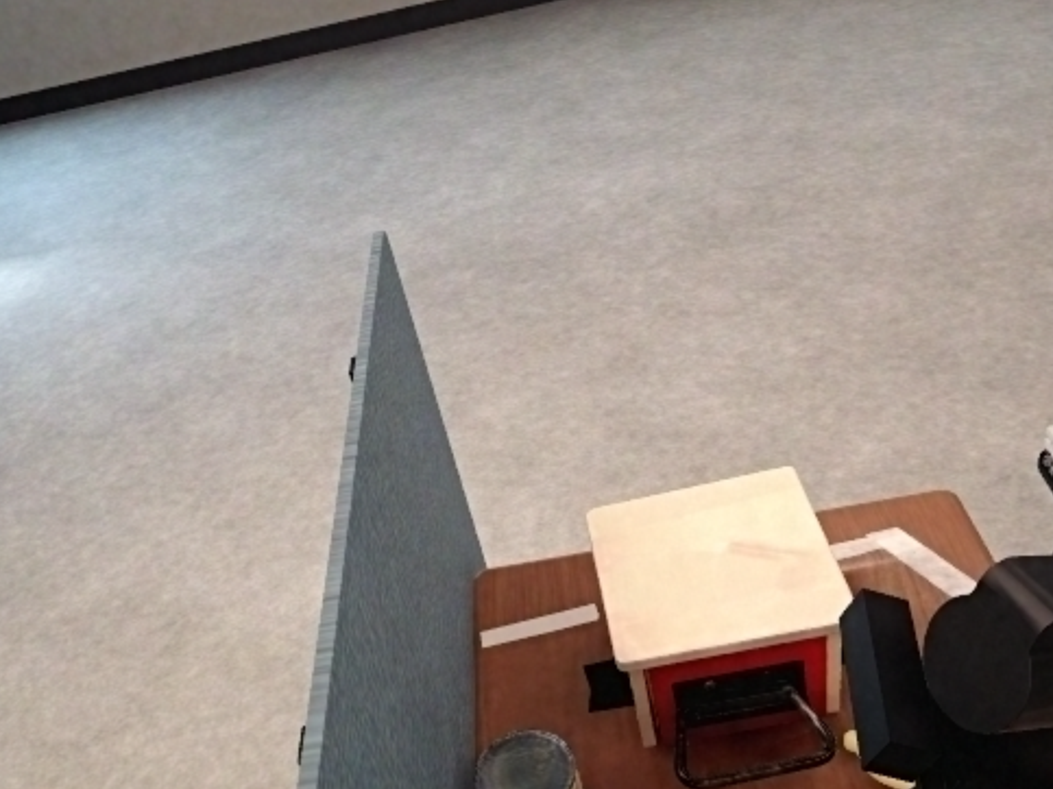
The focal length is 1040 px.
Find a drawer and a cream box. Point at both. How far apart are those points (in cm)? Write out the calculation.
Drawer: pixel (753, 694), depth: about 67.1 cm
Cream box: pixel (788, 585), depth: about 66.1 cm
Gap in the image plane: about 7.4 cm
Depth gap = 67.1 - 66.1 = 1.0 cm
Distance = sqrt(gap in the image plane^2 + depth gap^2) = sqrt(7.4^2 + 1.0^2) = 7.5 cm
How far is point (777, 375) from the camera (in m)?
2.11
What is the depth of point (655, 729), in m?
0.72
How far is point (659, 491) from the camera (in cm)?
191.9
